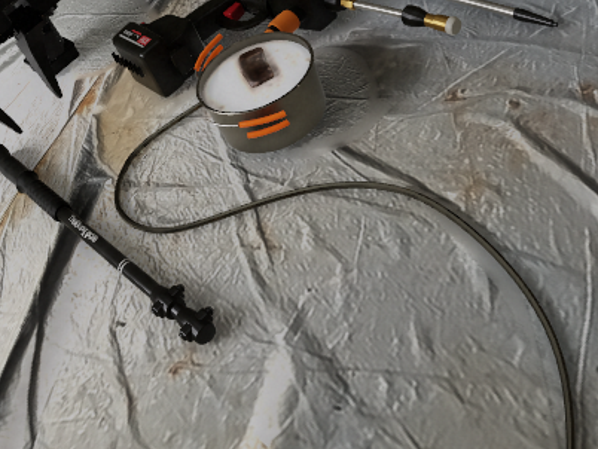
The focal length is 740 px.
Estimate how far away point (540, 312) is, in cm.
50.9
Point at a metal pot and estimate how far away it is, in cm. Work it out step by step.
Pixel: (258, 107)
Edges: (196, 96), (322, 89)
Size in pixels = √((322 - 196)² + (96 - 89)²) = 126 px
Physical size ≈ 12.8 cm
Distance from the camera = focal length × physical size / size in pixels = 740 × 12.8 / 126 = 75.2 cm
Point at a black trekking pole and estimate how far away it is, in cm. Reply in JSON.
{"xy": [40, 194], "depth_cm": 82.0}
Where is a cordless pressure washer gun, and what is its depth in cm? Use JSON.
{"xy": [155, 55], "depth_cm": 84.4}
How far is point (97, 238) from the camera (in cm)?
74.0
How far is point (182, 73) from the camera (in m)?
0.865
